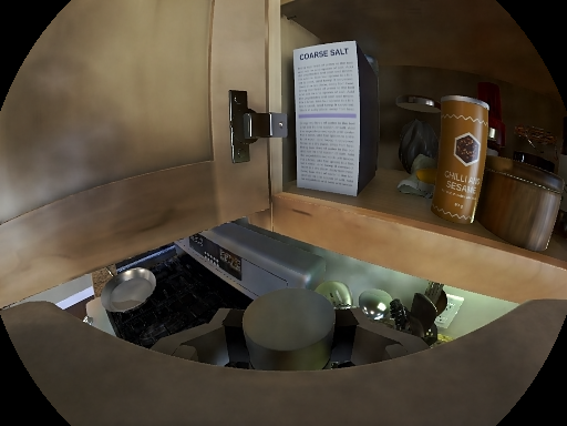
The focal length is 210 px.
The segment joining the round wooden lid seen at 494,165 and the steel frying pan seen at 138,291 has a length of 1006 millimeters.
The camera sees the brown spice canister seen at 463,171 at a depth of 123 millimeters.
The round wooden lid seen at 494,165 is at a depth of 111 millimeters.
